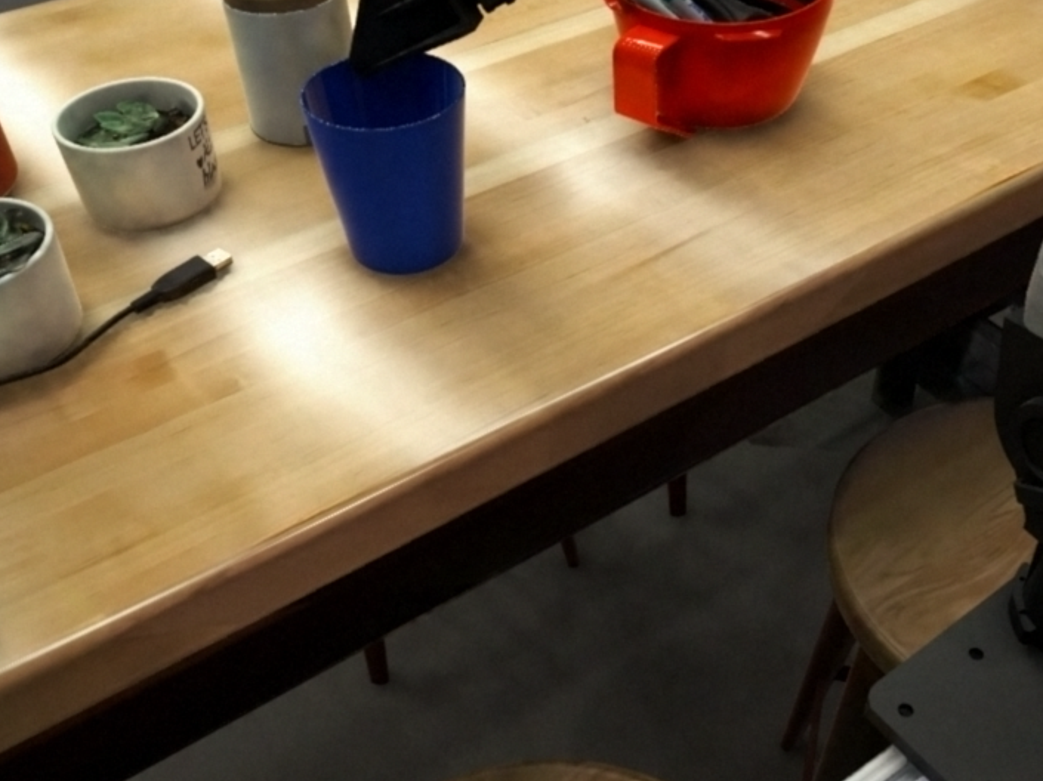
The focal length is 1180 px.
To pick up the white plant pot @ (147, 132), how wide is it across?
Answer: ~8 cm.
